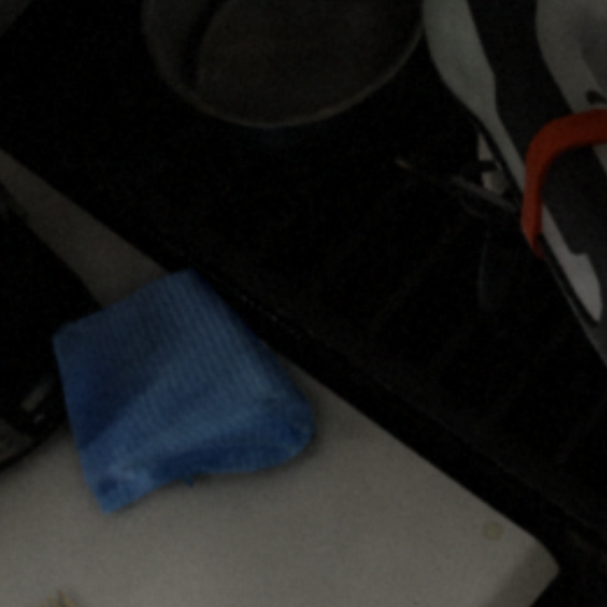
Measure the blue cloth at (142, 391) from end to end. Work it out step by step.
True size: about 14.5 cm
Edges: (67, 413), (272, 355)
Size in the image = sqrt((272 - 67)^2 + (413 - 355)^2) = 213 px
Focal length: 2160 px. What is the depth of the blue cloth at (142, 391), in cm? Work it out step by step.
Depth = focal length * true size / size in the image = 2160 * 14.5 / 213 = 147.0 cm
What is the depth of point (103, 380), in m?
1.48
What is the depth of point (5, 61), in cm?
154.2
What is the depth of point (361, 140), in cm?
144.0
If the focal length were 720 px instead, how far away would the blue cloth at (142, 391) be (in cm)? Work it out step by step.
Depth = focal length * true size / size in the image = 720 * 14.5 / 213 = 49.0 cm
